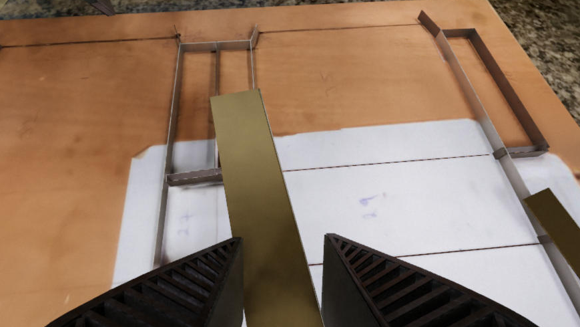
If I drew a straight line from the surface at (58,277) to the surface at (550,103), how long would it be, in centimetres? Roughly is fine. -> 39
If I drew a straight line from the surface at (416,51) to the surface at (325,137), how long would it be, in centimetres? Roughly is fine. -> 14
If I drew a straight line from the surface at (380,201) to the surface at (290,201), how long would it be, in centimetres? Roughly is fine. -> 11
